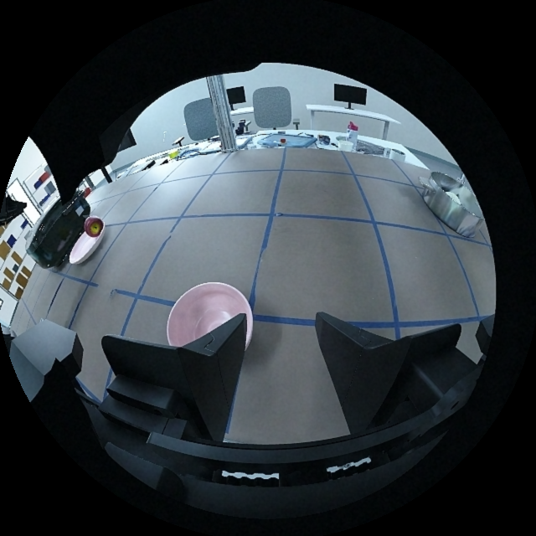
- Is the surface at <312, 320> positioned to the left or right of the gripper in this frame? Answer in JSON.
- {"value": "right"}
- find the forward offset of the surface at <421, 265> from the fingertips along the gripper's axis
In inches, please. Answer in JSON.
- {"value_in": 7.5}
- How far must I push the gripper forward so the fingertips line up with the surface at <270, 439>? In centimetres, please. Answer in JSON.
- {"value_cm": 1.9}
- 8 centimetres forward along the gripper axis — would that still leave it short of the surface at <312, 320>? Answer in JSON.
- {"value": true}
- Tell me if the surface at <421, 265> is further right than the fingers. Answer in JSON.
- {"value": true}
